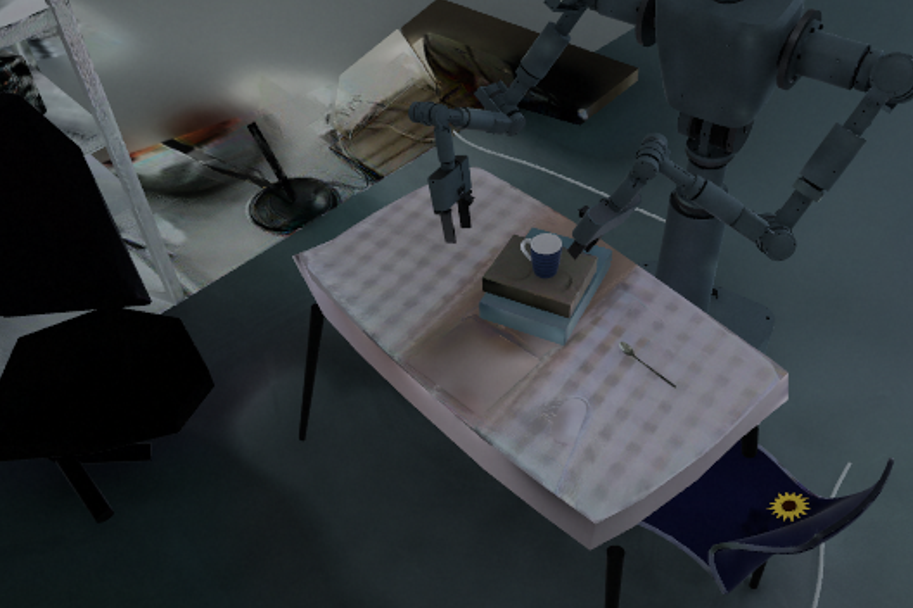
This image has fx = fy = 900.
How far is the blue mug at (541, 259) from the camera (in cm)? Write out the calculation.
Physical size ≈ 11.0 cm
Endpoints: (541, 233), (541, 278)
Size in pixels = 278 − 233 = 45 px
Distance from the camera = focal length × physical size / size in pixels = 900 × 11.0 / 45 = 220.0 cm
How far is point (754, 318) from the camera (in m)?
2.840
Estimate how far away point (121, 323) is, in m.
2.838
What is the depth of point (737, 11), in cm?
189.9
